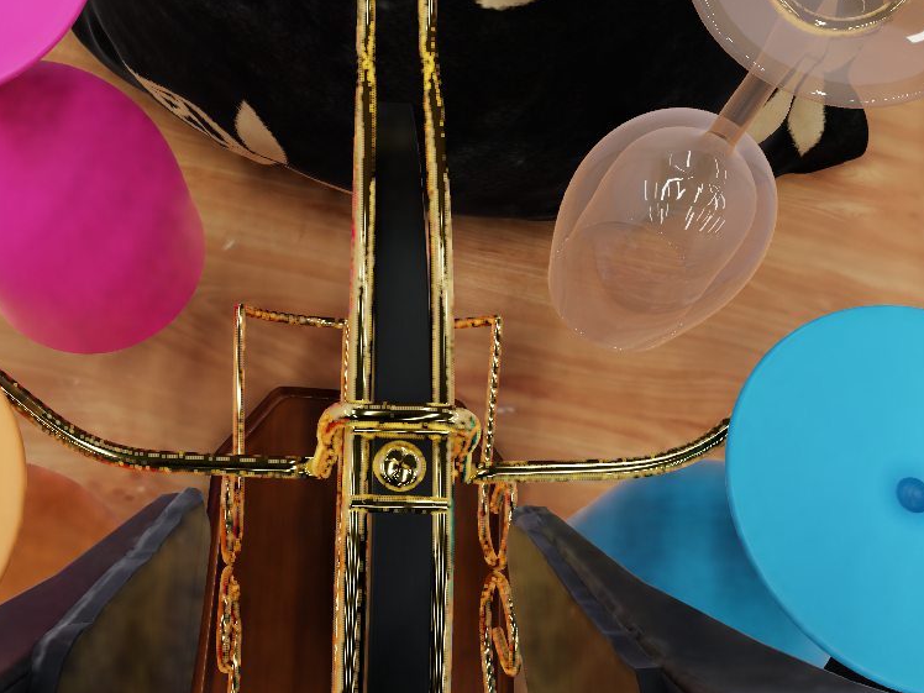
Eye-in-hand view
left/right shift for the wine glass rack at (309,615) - Left 26mm.
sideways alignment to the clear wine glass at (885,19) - Right 119mm.
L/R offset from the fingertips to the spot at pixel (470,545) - Right 45mm.
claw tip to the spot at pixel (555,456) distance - 341mm.
